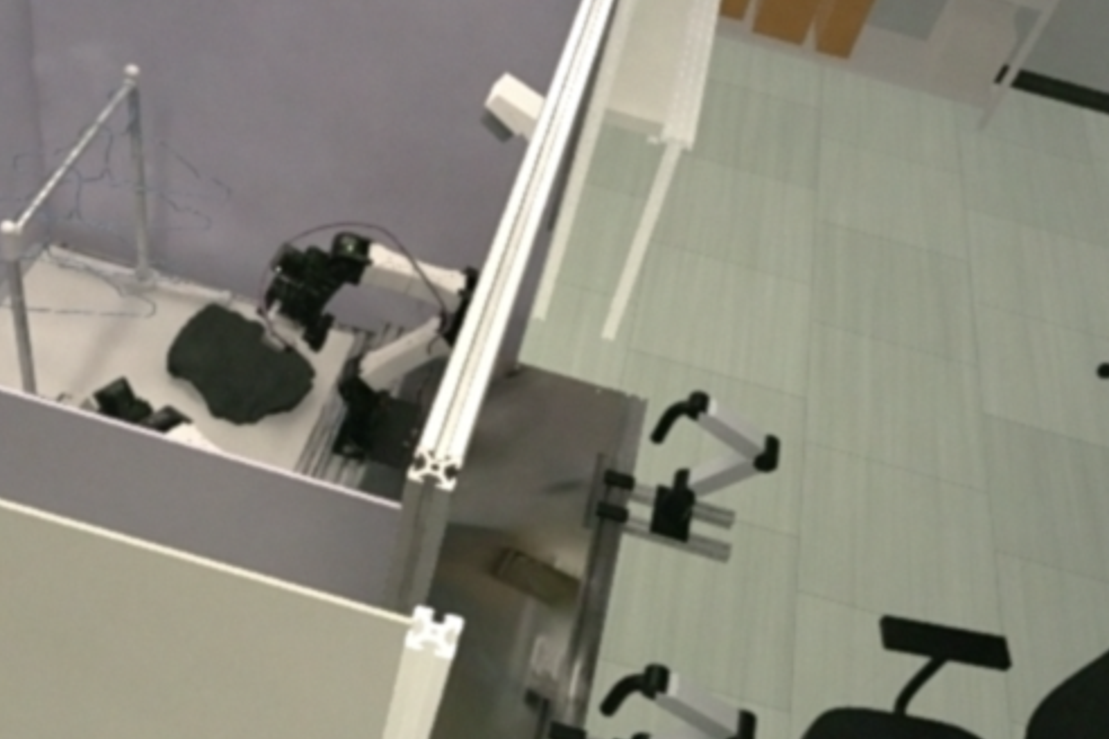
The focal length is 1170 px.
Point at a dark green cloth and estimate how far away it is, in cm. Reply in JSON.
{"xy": [237, 388], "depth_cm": 233.0}
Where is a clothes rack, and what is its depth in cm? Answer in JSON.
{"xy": [30, 384], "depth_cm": 202.9}
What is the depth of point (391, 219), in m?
2.368
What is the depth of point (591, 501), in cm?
235.5
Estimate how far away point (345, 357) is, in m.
2.483
